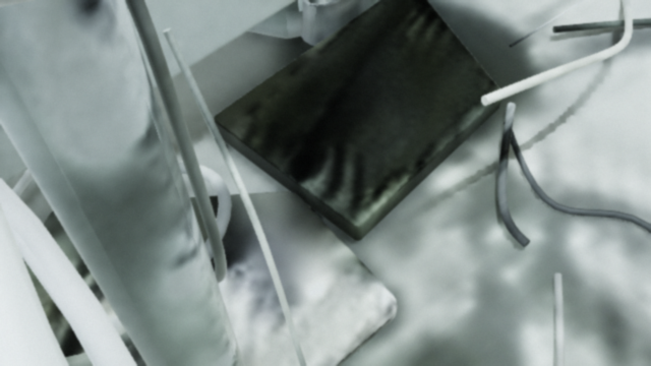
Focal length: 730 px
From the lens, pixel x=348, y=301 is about 17 inches away.
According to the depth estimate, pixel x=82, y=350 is 17 inches from the camera.
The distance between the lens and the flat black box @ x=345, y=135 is 19 inches.
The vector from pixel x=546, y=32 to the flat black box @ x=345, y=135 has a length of 8 inches.
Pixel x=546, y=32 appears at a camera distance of 22 inches.
